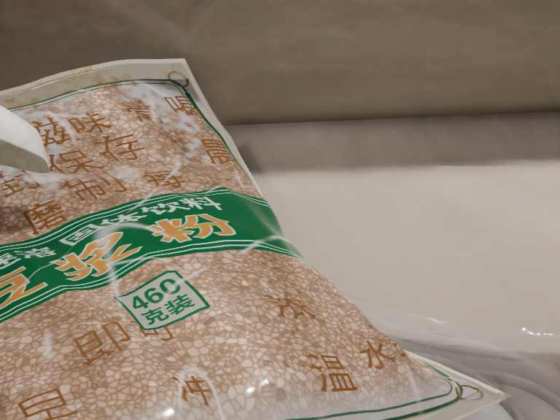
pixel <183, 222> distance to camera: 56.9 cm
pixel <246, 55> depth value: 68.3 cm
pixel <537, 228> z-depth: 67.9 cm
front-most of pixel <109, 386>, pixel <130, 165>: pixel <109, 386>
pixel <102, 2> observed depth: 65.5 cm
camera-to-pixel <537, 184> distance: 69.4 cm
